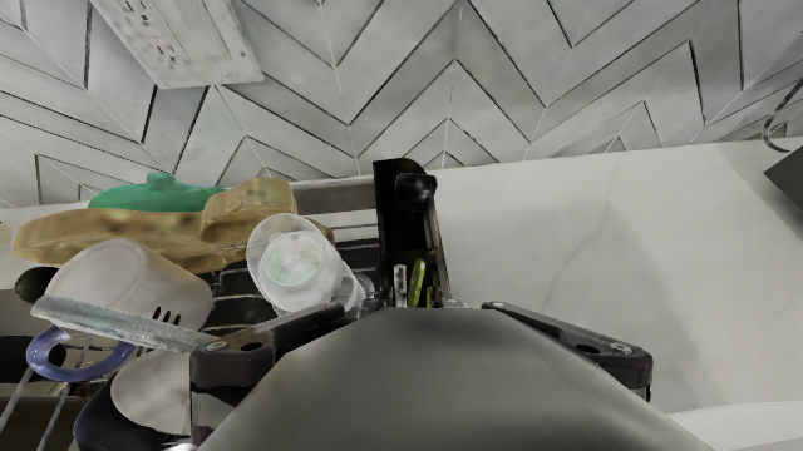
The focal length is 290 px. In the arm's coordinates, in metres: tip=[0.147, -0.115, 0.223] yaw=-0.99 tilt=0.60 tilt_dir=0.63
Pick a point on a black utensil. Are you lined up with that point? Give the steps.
Black utensil: at (417, 191)
Going straight down, the gripper lands at: (411, 344)
Error right in the picture ≈ 0.009 m
Error up in the picture ≈ 0.126 m
Picture right, in the arm's axes = (cos(yaw), sin(yaw)) = (cos(-0.99), sin(-0.99)) = (0.549, -0.836)
Picture up, in the arm's axes = (-sin(yaw), cos(yaw)) = (0.836, 0.549)
Move = error right · picture right + error up · picture up = 0.009 · (0.549, -0.836) + 0.126 · (0.836, 0.549) = (0.110, 0.062) m
Target = tip + move = (0.147, -0.115) + (0.110, 0.062) = (0.257, -0.053) m
Length of the move = √(0.110² + 0.062²) = 0.126 m
Lined up (within 0.02 m)? 0.126 ≥ 0.02, so no
